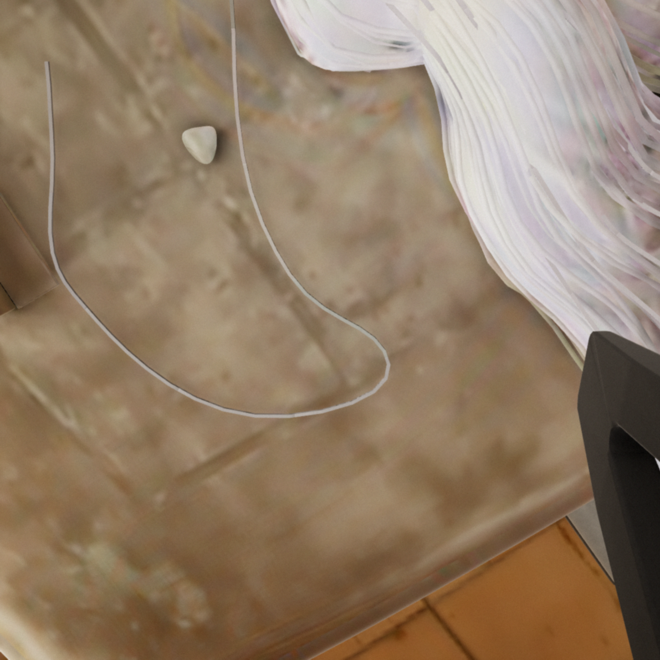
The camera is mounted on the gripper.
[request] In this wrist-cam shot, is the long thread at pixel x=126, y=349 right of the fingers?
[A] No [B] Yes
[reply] [A]
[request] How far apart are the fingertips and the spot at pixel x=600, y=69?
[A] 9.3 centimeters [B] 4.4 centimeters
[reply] [A]
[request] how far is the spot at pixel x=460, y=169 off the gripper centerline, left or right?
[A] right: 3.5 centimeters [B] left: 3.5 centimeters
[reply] [A]
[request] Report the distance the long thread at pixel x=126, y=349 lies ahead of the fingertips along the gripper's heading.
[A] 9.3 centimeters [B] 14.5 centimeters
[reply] [A]
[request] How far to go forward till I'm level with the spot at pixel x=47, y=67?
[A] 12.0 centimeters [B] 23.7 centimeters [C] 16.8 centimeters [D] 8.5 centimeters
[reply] [A]
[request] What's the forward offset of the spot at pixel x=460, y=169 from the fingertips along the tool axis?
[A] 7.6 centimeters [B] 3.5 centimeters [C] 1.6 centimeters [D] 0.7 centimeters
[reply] [A]
